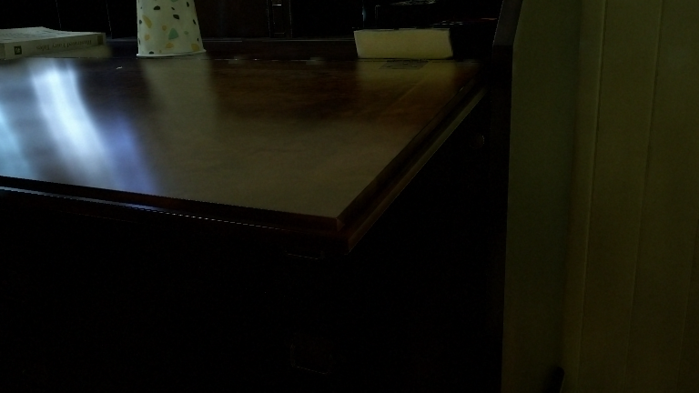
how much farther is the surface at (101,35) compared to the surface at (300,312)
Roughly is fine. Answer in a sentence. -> Behind the surface at (300,312), at a greater camera distance, sits the surface at (101,35), by 21 cm.
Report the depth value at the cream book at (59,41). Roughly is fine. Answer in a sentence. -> In camera coordinates, the cream book at (59,41) has a depth of 95 cm.
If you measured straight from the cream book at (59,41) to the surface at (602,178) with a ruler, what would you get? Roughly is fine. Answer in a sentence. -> The cream book at (59,41) and the surface at (602,178) are 89 cm apart.
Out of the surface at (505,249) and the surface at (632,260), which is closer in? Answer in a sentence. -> When the surface at (505,249) and the surface at (632,260) are compared by distance to the camera, the closer is the surface at (505,249).
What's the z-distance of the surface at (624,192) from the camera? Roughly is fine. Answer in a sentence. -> The estimated depth of the surface at (624,192) from the camera is 112 cm.
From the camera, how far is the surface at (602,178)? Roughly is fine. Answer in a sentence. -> The surface at (602,178) sits 113 cm from the camera.
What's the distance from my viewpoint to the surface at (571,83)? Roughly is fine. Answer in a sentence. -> The surface at (571,83) has a depth from the camera of 101 cm.
